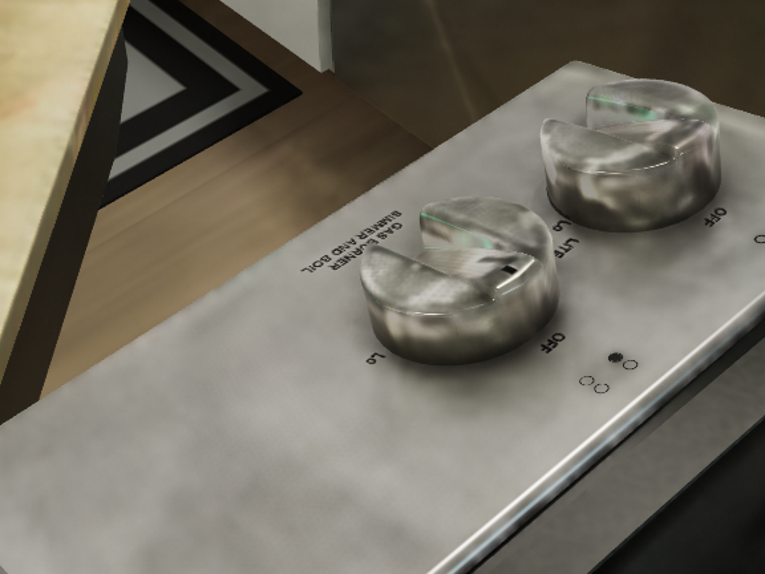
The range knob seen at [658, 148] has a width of 4.9 cm.
